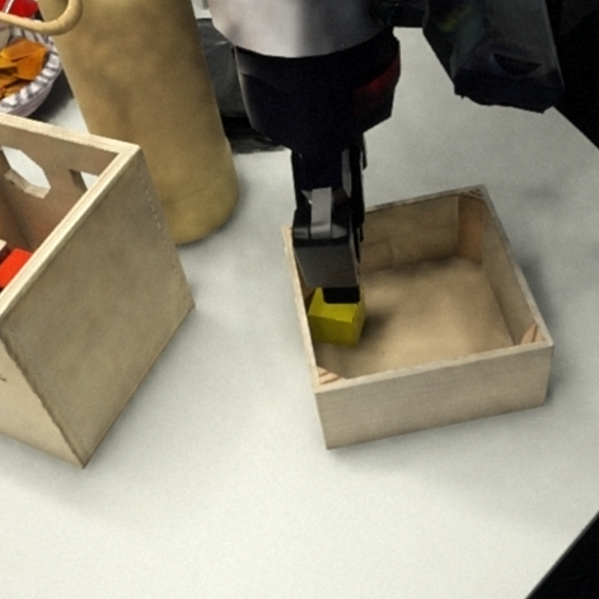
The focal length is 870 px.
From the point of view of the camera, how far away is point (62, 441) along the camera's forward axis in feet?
1.638

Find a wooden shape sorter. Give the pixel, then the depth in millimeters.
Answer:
(51, 360), 465 millimeters

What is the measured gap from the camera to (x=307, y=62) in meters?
0.371

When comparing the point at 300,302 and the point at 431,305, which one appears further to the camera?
the point at 431,305

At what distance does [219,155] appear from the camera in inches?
23.97

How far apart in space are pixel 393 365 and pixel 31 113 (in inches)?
16.74

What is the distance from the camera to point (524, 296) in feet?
1.610

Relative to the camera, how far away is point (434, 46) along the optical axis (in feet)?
1.179

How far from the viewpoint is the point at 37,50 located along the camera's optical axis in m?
0.768

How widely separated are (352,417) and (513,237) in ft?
0.640

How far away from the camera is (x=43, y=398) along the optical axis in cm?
46.7

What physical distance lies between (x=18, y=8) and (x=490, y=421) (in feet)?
2.021

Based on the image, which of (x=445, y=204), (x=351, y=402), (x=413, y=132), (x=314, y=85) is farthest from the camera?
(x=413, y=132)

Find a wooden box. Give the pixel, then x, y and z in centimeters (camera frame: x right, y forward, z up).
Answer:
(471, 346), at (10.6, 54.0, -2.9)

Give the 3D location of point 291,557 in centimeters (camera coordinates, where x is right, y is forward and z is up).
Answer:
(-0.4, 47.0, -14.0)

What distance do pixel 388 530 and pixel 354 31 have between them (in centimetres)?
26.5

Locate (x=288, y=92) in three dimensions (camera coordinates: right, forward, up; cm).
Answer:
(-0.5, 38.0, 9.0)

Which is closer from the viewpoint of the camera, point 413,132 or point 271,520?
point 271,520

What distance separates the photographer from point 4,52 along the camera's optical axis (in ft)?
2.539
